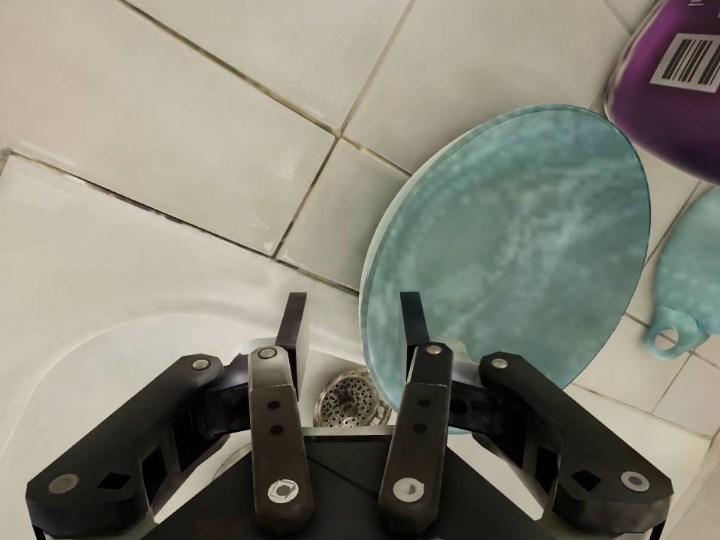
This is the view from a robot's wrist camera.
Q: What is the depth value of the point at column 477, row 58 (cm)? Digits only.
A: 22.7
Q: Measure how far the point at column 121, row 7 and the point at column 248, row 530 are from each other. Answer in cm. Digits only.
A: 15.3
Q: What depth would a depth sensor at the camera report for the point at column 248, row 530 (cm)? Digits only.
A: 10.7
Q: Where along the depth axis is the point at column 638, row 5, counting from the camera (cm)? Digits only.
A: 25.4
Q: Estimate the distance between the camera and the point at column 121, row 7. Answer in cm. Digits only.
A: 16.6
